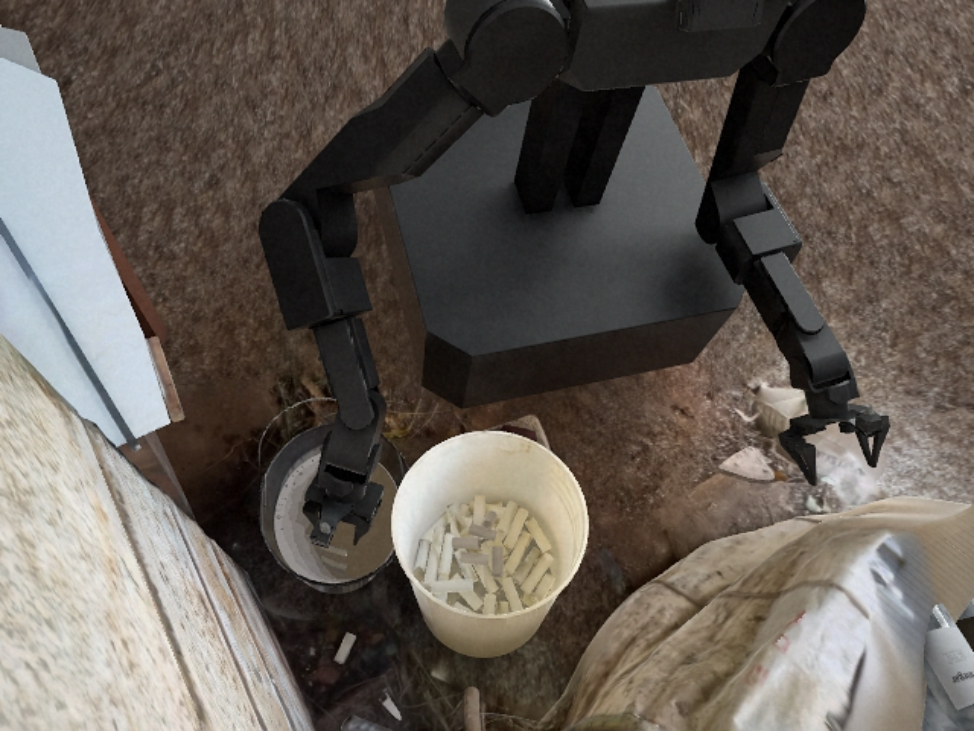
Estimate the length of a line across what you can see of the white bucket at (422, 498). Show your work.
Physical size ≈ 31.3 cm
Edge pixels: (424, 621), (543, 446)
Apparent size = √((543 − 424)² + (621 − 446)²) = 212 px
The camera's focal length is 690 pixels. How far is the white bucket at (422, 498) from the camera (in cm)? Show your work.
Depth = focal length × physical size ÷ apparent size = 690 × 31.3 ÷ 212 = 101.9 cm
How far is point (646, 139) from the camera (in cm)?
137.6
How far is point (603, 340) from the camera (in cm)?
118.1
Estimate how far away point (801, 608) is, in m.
0.83
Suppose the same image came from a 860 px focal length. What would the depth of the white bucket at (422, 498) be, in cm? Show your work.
Depth = focal length × physical size ÷ apparent size = 860 × 31.3 ÷ 212 = 127.0 cm
